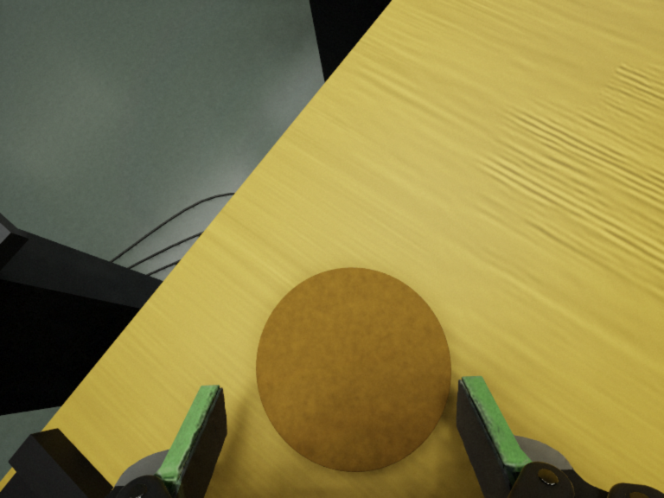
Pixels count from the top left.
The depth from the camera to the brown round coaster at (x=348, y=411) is 16.5 cm.
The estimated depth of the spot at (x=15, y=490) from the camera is 17.2 cm.
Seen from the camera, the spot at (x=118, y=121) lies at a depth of 117.6 cm.
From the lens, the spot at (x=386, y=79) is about 21.5 cm away.
